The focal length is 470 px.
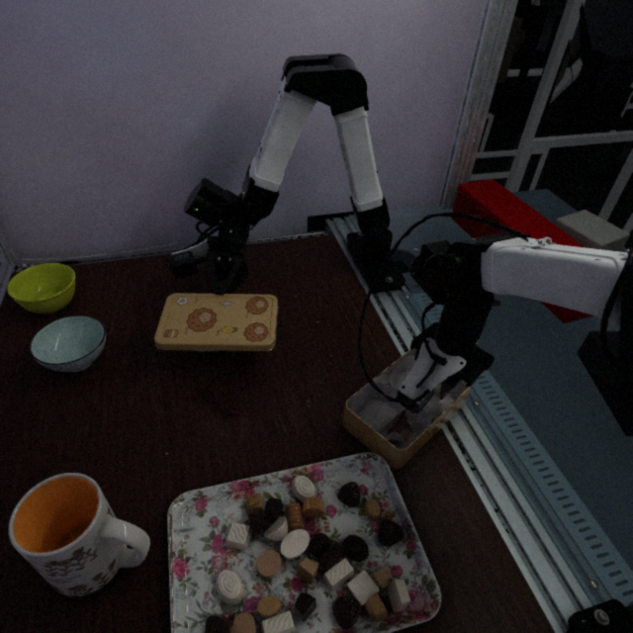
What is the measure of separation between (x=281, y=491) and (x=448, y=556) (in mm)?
230

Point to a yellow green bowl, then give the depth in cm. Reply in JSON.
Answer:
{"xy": [59, 288], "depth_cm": 93.5}

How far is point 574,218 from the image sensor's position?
1.050 m

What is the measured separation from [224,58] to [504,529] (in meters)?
0.924

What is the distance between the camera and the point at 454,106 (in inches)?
42.79

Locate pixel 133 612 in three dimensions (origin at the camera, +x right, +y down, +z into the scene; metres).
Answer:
(-0.208, 0.336, 0.530)

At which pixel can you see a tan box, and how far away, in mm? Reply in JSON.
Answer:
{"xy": [352, 420], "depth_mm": 693}

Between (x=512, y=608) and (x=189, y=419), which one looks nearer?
(x=512, y=608)

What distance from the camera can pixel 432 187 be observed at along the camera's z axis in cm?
121.7

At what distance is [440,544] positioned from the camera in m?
0.600

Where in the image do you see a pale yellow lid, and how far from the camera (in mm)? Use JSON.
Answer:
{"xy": [179, 330], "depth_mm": 757}

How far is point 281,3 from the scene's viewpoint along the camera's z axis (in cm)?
85.9

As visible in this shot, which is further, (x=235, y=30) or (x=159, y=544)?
(x=235, y=30)

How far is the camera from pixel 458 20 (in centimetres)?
96.5

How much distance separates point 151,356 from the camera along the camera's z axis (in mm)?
818

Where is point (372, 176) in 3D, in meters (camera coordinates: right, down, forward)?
(0.104, -0.260, 0.866)

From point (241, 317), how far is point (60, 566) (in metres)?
0.418

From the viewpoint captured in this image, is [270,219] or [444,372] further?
[270,219]

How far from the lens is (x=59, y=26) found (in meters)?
0.790

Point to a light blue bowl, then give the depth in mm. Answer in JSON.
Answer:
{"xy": [74, 349], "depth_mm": 801}

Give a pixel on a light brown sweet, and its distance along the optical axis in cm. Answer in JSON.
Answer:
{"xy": [267, 569], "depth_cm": 55.2}

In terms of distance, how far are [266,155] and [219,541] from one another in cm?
60.8

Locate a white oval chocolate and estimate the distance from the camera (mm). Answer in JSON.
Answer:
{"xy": [299, 536], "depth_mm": 582}
